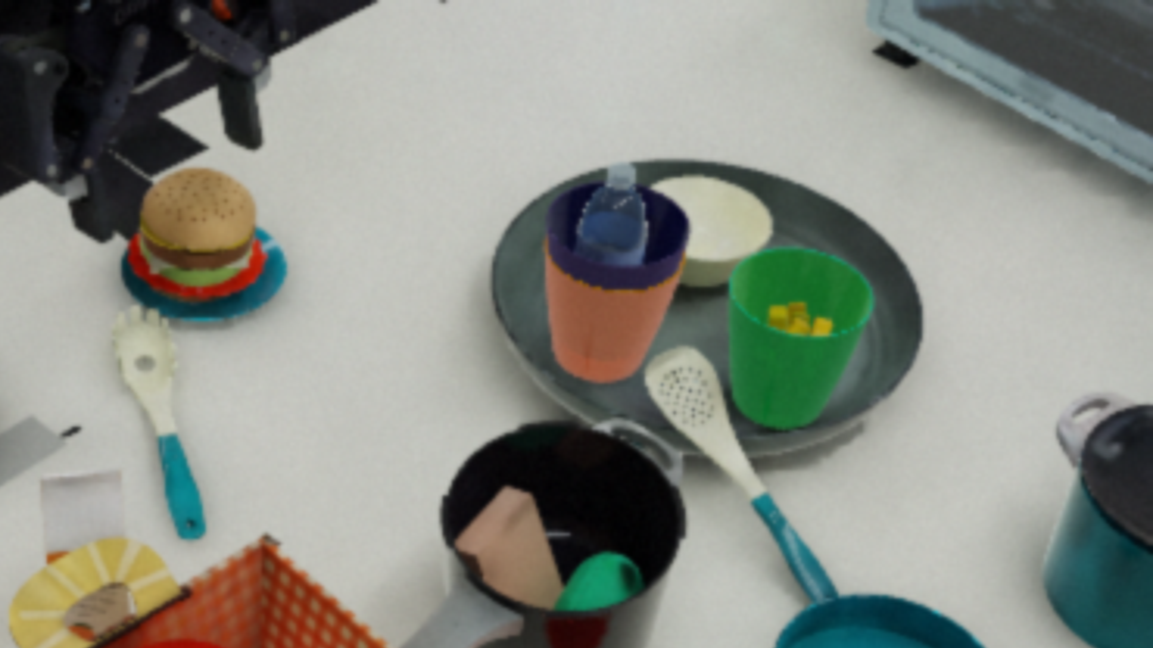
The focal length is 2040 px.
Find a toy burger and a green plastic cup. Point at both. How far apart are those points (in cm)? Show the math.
Toy burger: at (191, 210), depth ≈ 117.0 cm
Green plastic cup: at (777, 369), depth ≈ 109.7 cm
Difference across the image ≈ 33.4 cm
Depth difference = 117.0 − 109.7 = 7.3 cm
Straight-line distance = √(difference across the image² + depth difference²) = √(33.4² + 7.3²) = 34.2 cm
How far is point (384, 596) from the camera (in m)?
1.051
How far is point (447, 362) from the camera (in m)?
1.182
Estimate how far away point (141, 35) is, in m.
0.858
